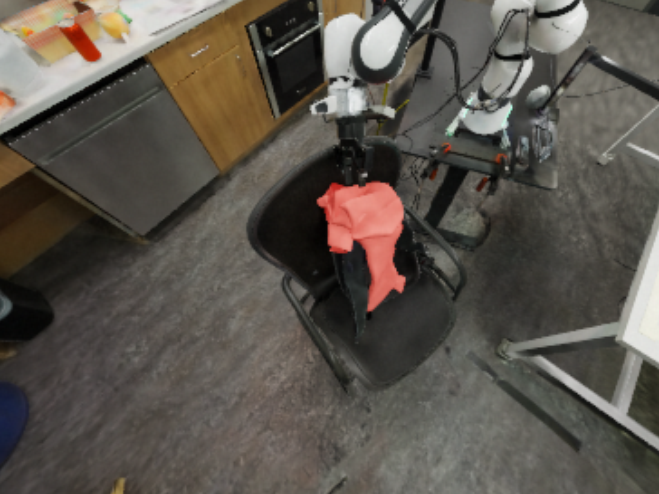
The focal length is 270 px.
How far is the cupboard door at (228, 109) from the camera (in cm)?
159.1
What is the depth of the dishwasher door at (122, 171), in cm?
129.6
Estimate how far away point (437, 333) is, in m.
1.058
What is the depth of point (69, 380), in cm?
137.3
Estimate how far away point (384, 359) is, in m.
1.001
